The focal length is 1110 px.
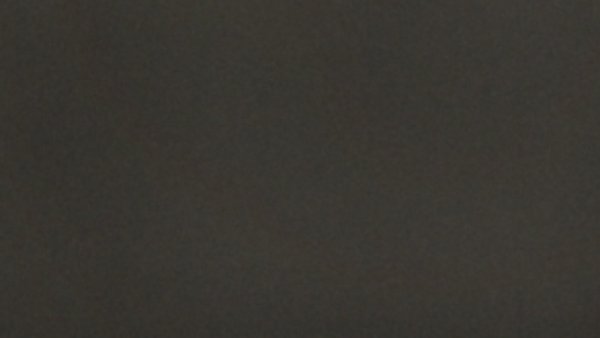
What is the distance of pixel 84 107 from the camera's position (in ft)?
0.273

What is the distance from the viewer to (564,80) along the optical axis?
0.084 meters

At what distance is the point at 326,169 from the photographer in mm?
86

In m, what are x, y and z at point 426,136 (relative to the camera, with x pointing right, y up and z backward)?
(0.010, 0.003, -0.085)

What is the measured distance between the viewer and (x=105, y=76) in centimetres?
8.2

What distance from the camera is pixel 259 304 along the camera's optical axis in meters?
0.091

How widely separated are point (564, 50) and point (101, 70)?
34 mm

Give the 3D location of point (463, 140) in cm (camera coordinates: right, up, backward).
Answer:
(1.2, 0.2, -8.5)

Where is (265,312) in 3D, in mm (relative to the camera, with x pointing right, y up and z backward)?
(-3, -12, -91)

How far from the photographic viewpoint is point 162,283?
0.090 meters

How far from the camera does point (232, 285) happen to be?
0.295 ft

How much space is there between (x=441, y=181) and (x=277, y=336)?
19 millimetres

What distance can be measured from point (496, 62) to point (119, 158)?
0.096ft

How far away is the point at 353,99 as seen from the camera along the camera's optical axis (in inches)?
3.29

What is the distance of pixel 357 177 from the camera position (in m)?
0.086
